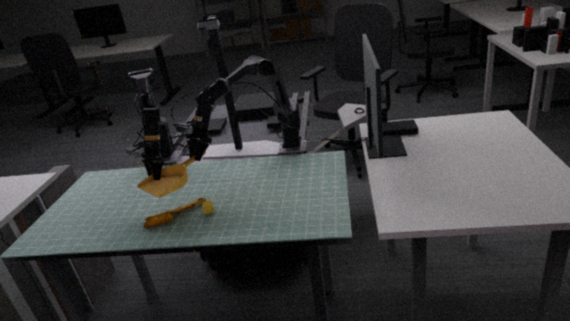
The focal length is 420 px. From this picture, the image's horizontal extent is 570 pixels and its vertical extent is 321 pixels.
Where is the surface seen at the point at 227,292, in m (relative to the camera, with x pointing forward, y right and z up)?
(2.196, -0.302, -0.696)

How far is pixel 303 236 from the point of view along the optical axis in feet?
4.329

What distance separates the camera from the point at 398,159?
5.501 feet

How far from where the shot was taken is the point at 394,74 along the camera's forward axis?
285.4 centimetres

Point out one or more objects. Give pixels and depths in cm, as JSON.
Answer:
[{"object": "yellow brush", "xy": [159, 217], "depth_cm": 151.2}, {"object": "yellow dustpan", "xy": [175, 175], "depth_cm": 157.8}]

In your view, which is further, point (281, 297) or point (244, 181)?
point (281, 297)

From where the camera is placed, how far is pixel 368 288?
2.089 meters

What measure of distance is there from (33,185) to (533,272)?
2409 millimetres

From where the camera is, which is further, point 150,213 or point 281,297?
point 281,297

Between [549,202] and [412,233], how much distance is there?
44.6cm

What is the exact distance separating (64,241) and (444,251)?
1.825 metres

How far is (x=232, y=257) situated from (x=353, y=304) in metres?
0.667

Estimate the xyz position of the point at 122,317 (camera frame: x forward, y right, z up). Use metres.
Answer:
(2.142, -0.834, -0.806)

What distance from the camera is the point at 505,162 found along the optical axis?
5.064 ft

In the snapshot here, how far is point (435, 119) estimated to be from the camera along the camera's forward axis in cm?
196.6

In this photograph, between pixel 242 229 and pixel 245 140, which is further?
pixel 245 140

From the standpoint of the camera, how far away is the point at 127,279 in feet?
7.872

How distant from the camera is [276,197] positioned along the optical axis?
154.7 cm
